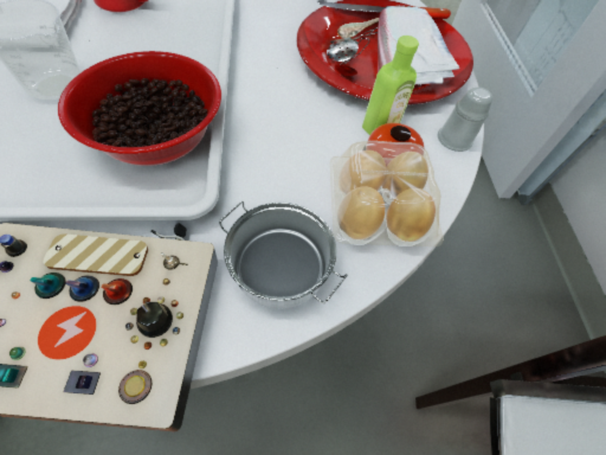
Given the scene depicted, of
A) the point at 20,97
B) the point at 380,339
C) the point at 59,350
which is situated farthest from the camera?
the point at 380,339

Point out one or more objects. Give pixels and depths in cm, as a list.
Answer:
- green bottle (379,111): 43.2 cm
- grey shaker (449,134): 45.3 cm
- red bowl (72,104): 38.8 cm
- silver pot (287,236): 37.9 cm
- wooden board (118,366): 27.6 cm

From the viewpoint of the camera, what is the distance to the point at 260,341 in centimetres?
32.2

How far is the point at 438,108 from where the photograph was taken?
0.507m

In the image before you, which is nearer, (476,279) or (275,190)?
(275,190)

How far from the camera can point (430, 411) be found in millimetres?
978

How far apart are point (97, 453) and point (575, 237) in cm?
148.3

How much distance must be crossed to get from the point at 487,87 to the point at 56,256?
1578mm

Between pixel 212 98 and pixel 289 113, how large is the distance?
11.0 centimetres

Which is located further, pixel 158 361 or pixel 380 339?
pixel 380 339

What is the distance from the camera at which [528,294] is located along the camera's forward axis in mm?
1183

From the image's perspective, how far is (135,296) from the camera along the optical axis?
1.004 feet

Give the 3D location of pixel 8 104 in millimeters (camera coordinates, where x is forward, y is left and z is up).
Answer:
(450, 356, 148)

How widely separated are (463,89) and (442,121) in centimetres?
8.4

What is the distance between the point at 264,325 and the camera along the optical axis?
0.330 m

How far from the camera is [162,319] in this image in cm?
28.5

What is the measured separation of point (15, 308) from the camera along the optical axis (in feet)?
0.966

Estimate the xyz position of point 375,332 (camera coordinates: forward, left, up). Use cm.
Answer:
(108.4, -21.2, -30.6)
